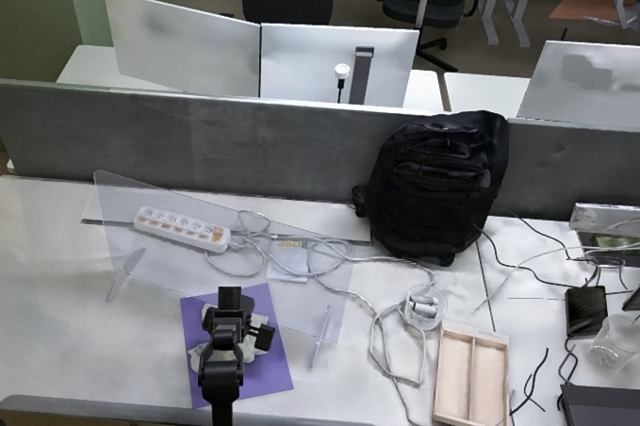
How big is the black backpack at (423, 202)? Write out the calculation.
Actual size: about 51.9 cm
Opposite edges: (389, 252), (486, 110)
Apparent size = sqrt((486 - 389)^2 + (252 - 110)^2) = 172 px
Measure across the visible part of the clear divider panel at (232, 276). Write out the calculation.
Actual size: about 69.4 cm
Opposite edges: (106, 239), (344, 309)
Apparent size = sqrt((344 - 106)^2 + (309 - 239)^2) = 248 px
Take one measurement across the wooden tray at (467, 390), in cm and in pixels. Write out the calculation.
Actual size: about 19.4 cm
Opposite edges: (435, 372), (508, 372)
Apparent size = 508 - 435 = 73 px
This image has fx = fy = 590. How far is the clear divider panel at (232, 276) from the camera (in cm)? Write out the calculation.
Distance from the camera = focal length * actual size / apparent size = 590 * 69.4 / 248 = 165.1 cm
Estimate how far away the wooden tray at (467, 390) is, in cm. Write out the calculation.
Distance from the camera = focal length * actual size / apparent size = 590 * 19.4 / 73 = 156.8 cm
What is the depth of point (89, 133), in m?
1.865
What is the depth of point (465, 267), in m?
1.830
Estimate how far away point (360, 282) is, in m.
1.772
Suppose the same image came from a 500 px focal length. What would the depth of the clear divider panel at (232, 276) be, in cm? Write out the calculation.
Distance from the camera = focal length * actual size / apparent size = 500 * 69.4 / 248 = 139.9 cm
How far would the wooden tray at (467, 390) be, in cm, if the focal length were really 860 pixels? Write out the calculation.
Distance from the camera = focal length * actual size / apparent size = 860 * 19.4 / 73 = 228.5 cm
